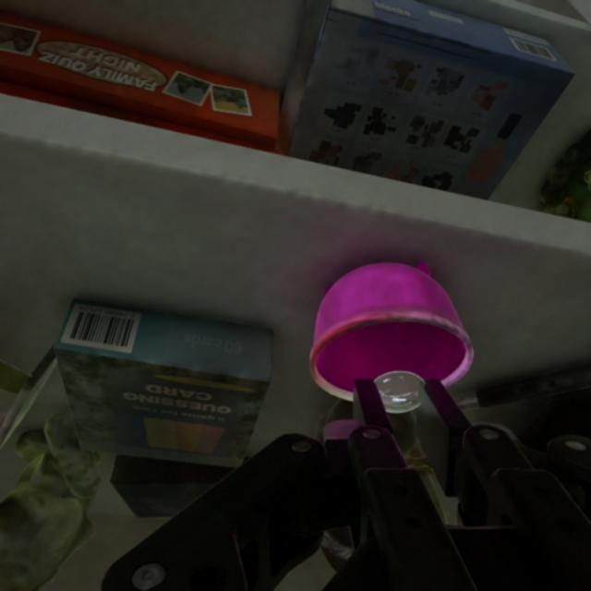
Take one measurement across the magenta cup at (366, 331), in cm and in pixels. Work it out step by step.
True span: about 5.0 cm
Endpoints: (314, 339), (458, 319)
Span in the image = sqrt((458 - 314)^2 + (339 - 319)^2) = 145 px
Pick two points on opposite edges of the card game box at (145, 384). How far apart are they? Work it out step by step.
True span: about 8.5 cm
Endpoints: (60, 371), (263, 402)
Span in the image = sqrt((263 - 60)^2 + (402 - 371)^2) = 205 px
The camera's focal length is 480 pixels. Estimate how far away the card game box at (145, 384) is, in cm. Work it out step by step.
Distance = focal length * true span / span in the image = 480 * 8.5 / 205 = 19.9 cm
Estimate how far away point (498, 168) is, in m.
0.418
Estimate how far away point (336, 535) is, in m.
0.300
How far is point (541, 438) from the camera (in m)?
0.240
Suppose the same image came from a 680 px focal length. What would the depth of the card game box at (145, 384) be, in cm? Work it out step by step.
Distance = focal length * true span / span in the image = 680 * 8.5 / 205 = 28.2 cm
